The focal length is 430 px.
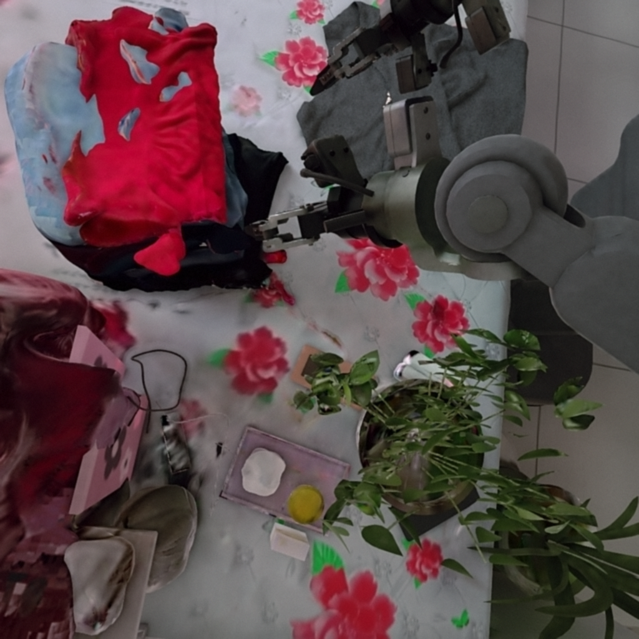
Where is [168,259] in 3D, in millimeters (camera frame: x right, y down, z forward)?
(-183, -72, 521)

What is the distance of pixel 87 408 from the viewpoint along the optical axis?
618 millimetres

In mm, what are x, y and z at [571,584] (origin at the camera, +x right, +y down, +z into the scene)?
(594, 625, 1014)

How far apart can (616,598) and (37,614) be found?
3.540ft

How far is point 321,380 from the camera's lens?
0.603 meters

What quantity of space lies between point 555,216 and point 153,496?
2.246 feet

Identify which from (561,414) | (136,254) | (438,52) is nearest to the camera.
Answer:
(561,414)

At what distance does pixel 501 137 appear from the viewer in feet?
1.005

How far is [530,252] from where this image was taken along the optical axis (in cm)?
29.7

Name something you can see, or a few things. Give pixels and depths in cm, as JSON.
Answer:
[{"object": "leafy plant", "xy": [424, 465], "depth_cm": 71.7}, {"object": "pink gift box", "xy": [103, 469], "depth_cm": 65.5}, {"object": "red garment", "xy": [117, 193], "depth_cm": 53.2}, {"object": "small white carton", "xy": [290, 542], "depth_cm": 71.7}]

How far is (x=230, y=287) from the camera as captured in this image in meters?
0.822

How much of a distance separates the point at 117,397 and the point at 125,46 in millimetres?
496

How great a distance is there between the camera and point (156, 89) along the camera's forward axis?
57.6 centimetres

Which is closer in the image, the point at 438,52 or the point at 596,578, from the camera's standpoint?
the point at 596,578

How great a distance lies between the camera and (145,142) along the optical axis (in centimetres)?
56.4

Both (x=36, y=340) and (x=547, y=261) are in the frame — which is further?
(x=36, y=340)

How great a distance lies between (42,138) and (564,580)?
45.12 inches

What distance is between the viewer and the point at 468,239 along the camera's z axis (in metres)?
0.311
